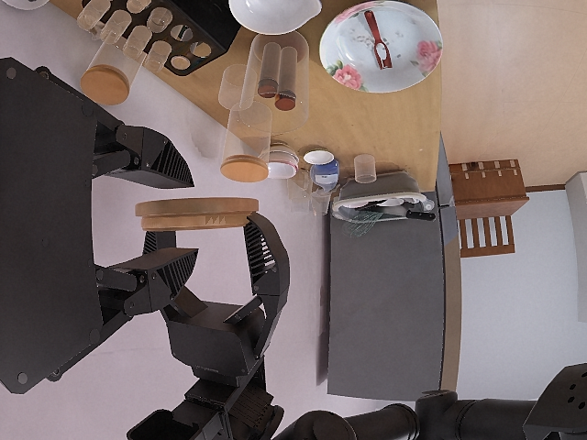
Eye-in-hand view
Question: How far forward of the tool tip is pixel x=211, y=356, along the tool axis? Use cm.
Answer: 1.9 centimeters

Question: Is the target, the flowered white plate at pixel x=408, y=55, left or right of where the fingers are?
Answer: right

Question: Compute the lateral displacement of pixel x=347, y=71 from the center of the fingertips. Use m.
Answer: 0.151 meters to the right

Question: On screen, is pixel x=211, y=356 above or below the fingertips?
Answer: below

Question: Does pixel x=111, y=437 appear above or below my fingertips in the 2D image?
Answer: below

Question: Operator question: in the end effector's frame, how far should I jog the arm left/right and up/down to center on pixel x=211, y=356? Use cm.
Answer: 0.9 centimeters to the right, 11.6 centimeters down

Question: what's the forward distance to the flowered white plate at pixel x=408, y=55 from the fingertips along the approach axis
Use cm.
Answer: 22.7 centimeters

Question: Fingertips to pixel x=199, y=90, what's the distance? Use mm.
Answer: 440 millimeters

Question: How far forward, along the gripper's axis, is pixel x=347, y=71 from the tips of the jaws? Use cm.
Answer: 25.8 centimeters

